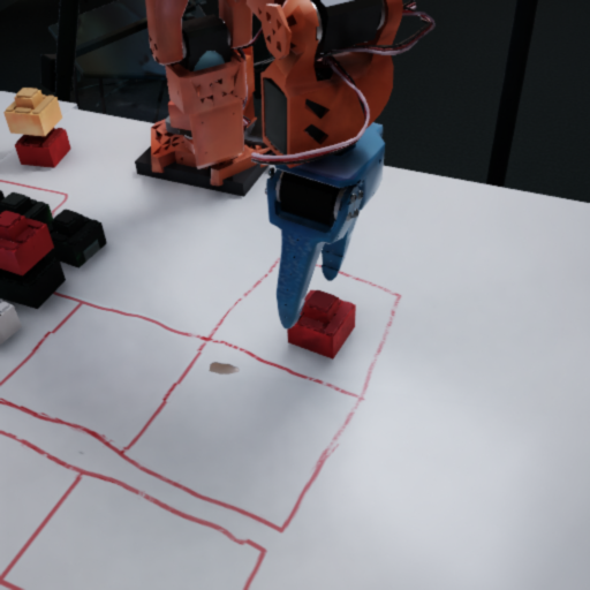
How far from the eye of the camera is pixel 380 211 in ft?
1.842

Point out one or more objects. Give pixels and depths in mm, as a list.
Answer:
- red block (319, 331): 439 mm
- yellow block (43, 108): 597 mm

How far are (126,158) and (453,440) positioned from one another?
38.3 centimetres

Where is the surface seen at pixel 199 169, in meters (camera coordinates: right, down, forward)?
(-0.077, -0.101, 0.591)

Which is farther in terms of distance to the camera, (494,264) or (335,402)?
(494,264)

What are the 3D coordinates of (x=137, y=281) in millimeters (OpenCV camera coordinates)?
(-110, -9, 510)

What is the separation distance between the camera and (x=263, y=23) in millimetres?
331

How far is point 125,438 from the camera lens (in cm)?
41.0

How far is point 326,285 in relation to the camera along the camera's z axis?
0.500 m

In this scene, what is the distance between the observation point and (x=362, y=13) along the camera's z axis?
32.8 cm

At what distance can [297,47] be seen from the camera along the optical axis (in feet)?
1.071

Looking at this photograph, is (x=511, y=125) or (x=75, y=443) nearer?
(x=75, y=443)

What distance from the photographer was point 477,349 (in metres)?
0.451

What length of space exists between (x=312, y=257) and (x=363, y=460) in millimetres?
113

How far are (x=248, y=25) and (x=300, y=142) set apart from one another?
193 mm

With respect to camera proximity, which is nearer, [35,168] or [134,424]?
[134,424]

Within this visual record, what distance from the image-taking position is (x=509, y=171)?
76.63 inches

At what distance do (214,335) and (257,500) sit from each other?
4.91 inches
